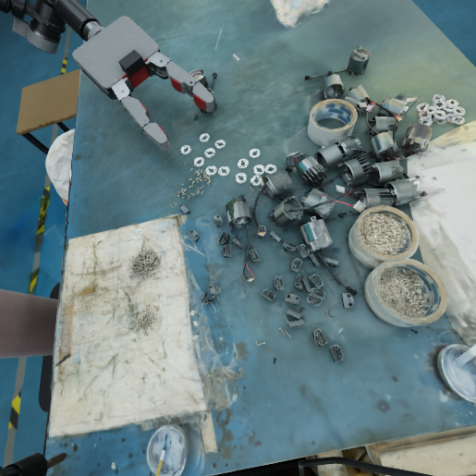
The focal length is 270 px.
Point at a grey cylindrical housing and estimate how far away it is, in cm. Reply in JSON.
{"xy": [286, 207], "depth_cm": 50.5}
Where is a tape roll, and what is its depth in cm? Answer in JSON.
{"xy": [357, 235], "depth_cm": 44.3}
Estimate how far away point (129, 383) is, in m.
0.442
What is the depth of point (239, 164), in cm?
60.2
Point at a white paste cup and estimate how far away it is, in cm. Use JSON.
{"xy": [175, 466], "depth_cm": 38.5}
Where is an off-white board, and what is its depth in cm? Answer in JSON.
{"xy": [166, 358], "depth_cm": 45.0}
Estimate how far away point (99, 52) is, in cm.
54.5
